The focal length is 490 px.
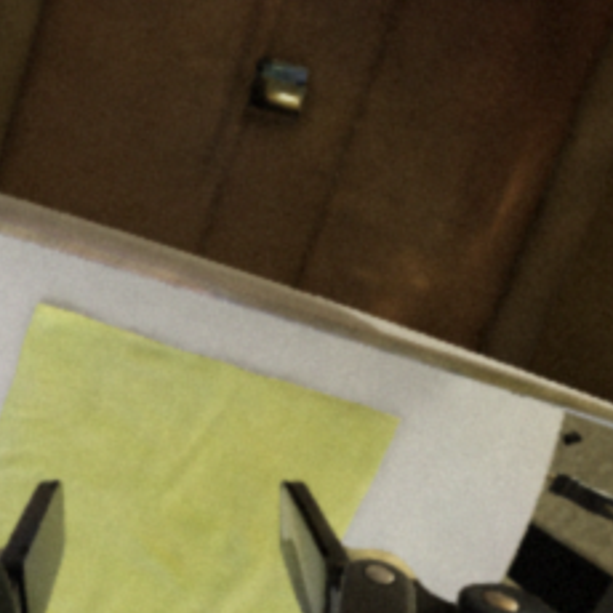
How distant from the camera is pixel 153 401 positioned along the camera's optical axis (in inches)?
16.66

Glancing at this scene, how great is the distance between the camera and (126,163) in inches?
15.72

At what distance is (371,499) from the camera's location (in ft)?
1.648

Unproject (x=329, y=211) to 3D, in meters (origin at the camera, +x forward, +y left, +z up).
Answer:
(0.456, -0.004, 0.078)

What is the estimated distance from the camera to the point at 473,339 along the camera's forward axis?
505 mm

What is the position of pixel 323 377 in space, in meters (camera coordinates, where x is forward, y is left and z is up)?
(0.478, -0.003, -0.070)

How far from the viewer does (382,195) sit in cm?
46.9

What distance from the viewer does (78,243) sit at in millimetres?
168

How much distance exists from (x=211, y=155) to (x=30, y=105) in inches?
6.21

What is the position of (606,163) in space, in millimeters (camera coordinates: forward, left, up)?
(462, -199, 99)

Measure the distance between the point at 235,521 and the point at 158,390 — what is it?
15.2 centimetres

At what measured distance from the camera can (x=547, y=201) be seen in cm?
50.5

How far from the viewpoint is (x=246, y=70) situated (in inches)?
16.78

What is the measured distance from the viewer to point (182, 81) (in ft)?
1.346
